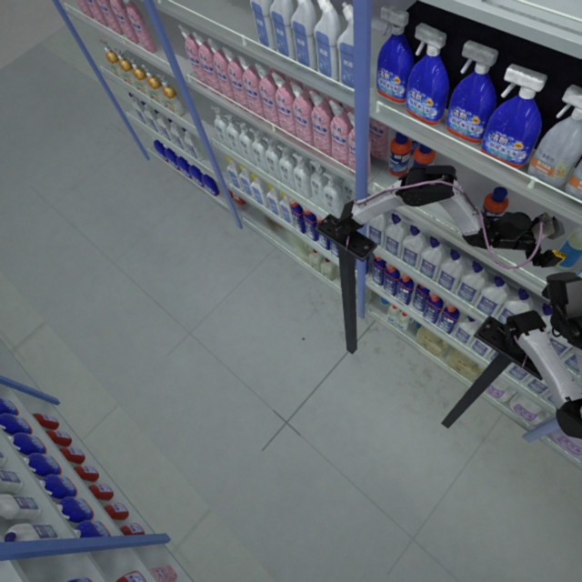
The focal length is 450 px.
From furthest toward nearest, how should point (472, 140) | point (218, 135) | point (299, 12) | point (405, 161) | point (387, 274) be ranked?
point (218, 135), point (387, 274), point (405, 161), point (299, 12), point (472, 140)

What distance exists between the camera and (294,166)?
2.017 metres

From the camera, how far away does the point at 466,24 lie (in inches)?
43.33

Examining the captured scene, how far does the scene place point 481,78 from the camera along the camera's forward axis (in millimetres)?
1047

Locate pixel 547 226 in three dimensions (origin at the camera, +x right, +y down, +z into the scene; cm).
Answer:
(70.6, -17.6, 124.2)

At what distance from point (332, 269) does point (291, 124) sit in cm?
100.9

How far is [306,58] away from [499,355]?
3.501 feet

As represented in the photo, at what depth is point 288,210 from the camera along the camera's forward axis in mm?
2344

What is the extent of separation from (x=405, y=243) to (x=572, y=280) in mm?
840

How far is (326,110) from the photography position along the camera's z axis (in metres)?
1.527

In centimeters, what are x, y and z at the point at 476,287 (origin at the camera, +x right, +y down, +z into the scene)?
(67.3, -1.2, 163.4)

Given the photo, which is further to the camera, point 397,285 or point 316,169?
point 397,285

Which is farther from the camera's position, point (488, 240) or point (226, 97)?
point (226, 97)

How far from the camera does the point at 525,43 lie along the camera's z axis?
3.422 feet

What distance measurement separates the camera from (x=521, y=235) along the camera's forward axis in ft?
4.072

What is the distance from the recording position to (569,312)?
947 millimetres

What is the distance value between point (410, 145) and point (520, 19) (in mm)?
664
